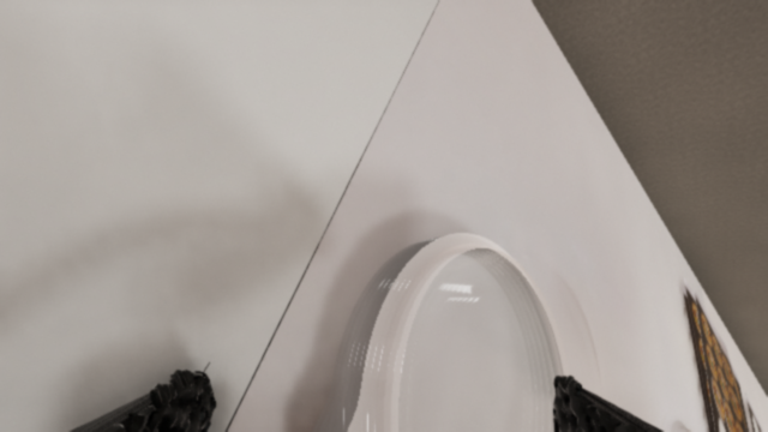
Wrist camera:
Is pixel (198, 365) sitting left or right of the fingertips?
left

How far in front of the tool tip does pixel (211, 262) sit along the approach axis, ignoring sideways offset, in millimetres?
around 28 mm

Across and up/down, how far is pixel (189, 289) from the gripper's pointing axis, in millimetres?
60 mm left and 21 mm up

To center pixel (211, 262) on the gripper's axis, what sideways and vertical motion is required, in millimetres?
56 mm left and 27 mm up

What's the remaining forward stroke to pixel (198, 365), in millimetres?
around 11 mm

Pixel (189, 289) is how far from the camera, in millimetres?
around 105 mm

